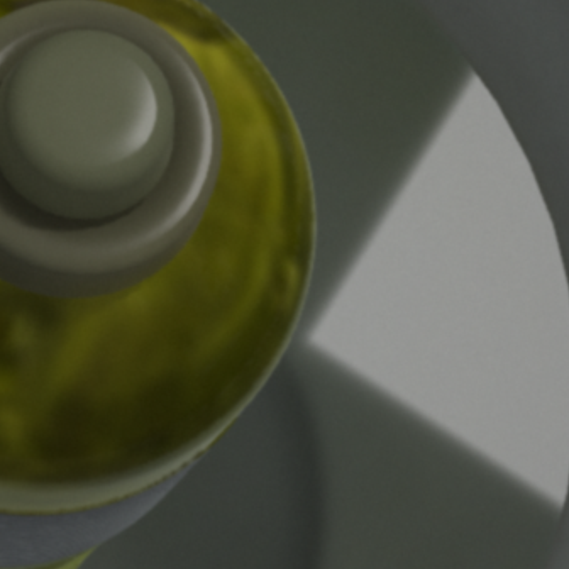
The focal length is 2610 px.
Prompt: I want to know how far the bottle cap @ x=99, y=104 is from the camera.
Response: 24.4 cm

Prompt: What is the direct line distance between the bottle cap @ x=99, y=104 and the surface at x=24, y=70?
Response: 0.8 cm

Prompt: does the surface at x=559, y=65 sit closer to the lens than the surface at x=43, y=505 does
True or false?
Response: false

